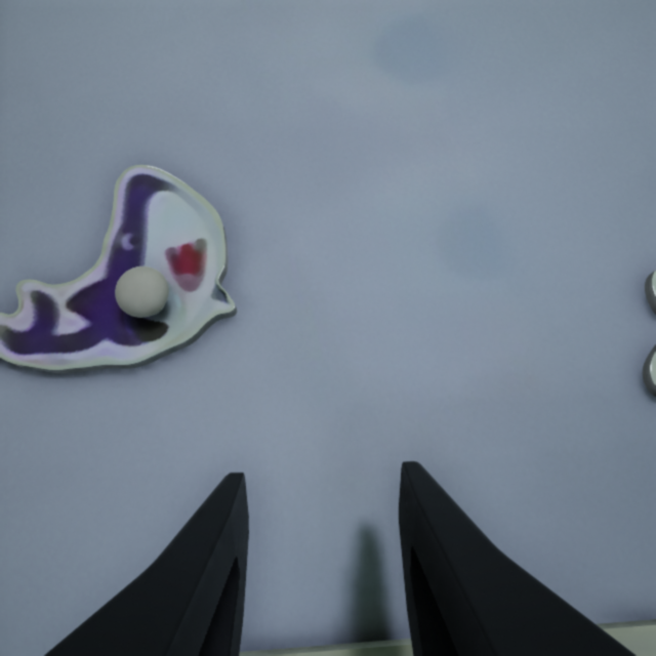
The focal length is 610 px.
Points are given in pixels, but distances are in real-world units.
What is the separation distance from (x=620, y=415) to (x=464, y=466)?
4.1 cm

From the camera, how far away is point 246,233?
0.539 feet

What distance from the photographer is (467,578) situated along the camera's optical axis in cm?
7.1

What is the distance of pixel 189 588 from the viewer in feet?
0.243

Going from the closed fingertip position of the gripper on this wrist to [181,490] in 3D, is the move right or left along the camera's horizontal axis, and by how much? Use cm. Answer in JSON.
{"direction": "left", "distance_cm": 3.4}

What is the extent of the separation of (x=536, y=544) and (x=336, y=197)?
101mm

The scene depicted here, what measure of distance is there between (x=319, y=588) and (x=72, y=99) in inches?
5.90

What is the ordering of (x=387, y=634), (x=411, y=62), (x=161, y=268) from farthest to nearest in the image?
(x=411, y=62)
(x=161, y=268)
(x=387, y=634)

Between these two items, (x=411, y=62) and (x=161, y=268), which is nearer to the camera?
(x=161, y=268)

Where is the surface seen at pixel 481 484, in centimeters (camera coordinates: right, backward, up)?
(3.6, -14.4, -3.7)

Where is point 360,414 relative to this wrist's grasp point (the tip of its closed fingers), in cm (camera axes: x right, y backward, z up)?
(0.9, -3.5, 1.0)

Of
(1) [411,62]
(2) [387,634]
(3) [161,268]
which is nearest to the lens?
(2) [387,634]

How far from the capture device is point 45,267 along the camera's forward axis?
16.2 centimetres

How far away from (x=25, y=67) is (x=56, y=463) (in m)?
0.118

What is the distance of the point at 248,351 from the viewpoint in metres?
0.155

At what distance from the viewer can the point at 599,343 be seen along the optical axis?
15.4cm

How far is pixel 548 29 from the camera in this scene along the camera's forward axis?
182 millimetres

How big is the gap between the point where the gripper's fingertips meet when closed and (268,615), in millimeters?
42

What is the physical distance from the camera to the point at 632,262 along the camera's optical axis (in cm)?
16.0

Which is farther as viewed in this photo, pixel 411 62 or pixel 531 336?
pixel 411 62

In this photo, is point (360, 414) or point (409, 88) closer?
point (360, 414)

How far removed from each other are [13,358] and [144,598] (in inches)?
3.91

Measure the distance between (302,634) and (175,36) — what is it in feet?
0.551

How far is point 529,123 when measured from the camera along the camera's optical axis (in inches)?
6.81

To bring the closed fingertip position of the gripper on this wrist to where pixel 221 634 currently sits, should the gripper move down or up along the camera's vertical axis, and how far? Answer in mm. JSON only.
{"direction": "down", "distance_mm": 18}

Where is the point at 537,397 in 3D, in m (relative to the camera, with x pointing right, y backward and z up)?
(0.052, -0.150, -0.017)

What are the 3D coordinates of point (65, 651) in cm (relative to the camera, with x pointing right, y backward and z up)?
(-2.7, -6.3, -3.3)
